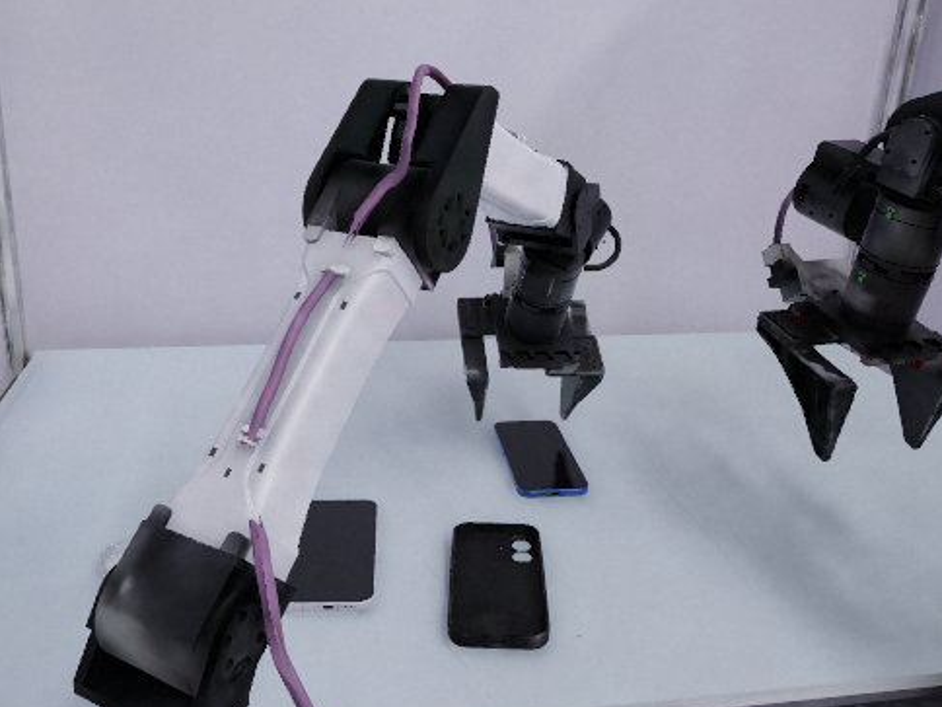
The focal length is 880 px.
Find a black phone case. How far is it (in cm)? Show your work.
Location: (493, 583)
Opposite edges: (449, 586), (546, 586)
Size in pixels = 546 - 449 = 97 px
Physical size: about 7.8 cm
Distance = focal length * physical size / size in pixels = 880 * 7.8 / 97 = 70.8 cm
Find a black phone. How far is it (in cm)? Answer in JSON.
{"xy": [534, 452], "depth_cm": 91.2}
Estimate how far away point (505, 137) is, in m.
0.63
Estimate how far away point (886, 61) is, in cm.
123.1
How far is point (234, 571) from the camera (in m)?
0.43
